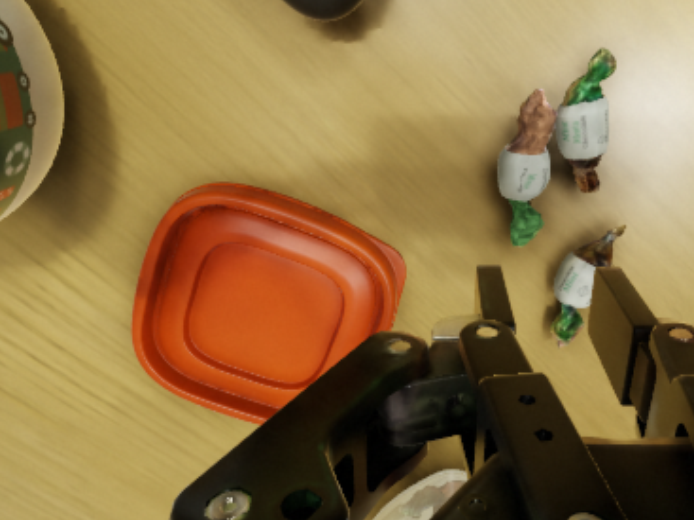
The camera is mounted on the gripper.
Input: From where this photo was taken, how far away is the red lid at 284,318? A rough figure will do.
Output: 11in
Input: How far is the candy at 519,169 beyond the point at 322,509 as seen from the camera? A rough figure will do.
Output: 6in
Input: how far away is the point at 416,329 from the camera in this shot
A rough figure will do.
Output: 11in
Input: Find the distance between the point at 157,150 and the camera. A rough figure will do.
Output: 10in
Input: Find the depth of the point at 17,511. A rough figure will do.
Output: 14in
